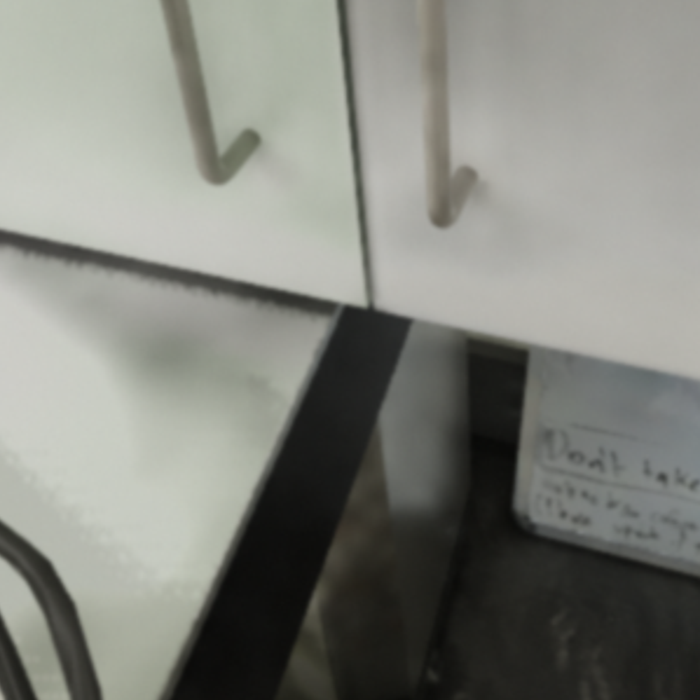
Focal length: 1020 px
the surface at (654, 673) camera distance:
0.772 m
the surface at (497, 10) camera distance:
0.289 m
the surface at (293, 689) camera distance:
0.694 m
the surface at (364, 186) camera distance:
0.360 m
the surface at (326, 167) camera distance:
0.360 m
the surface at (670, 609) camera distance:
0.803 m
